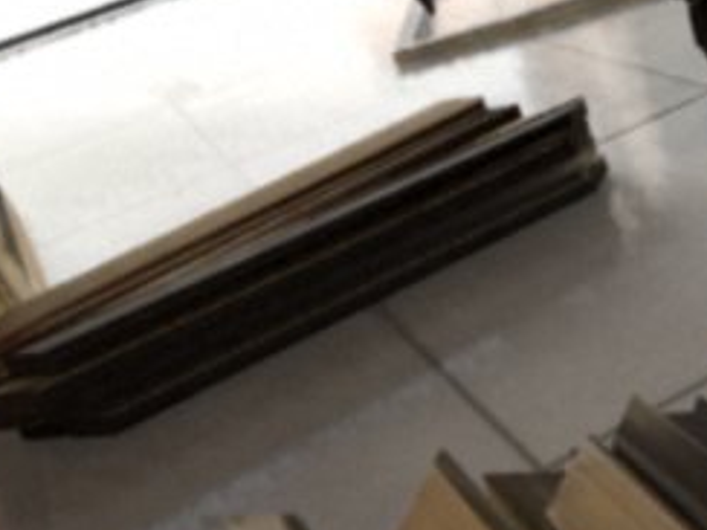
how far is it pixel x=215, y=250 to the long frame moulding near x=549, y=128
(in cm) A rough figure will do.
That's roughly 20 centimetres.
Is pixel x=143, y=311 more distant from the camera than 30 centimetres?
Yes.
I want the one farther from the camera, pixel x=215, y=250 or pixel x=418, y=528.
Pixel x=215, y=250 is the farther one.
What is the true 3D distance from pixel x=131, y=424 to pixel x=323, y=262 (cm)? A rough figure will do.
Somewhere around 13 centimetres.
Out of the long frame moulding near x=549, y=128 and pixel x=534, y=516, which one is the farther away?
The long frame moulding near x=549, y=128 is further.
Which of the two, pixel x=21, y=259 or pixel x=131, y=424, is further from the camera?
Pixel x=21, y=259 is the farther one.
